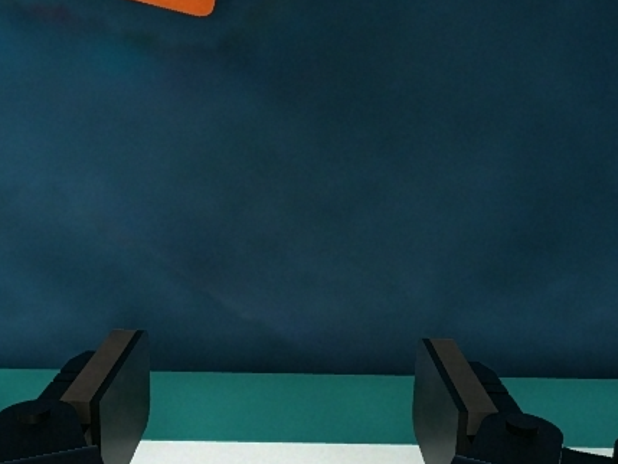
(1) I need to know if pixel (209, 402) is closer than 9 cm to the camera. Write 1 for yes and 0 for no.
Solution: 0
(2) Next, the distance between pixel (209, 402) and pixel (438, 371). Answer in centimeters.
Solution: ~6 cm
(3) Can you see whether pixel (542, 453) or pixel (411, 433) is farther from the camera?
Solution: pixel (411, 433)
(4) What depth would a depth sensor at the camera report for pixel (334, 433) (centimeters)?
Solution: ~16 cm
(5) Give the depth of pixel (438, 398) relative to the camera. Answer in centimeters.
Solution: ~13 cm
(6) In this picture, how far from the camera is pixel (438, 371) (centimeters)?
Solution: ~13 cm
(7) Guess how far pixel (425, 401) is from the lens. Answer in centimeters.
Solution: ~14 cm
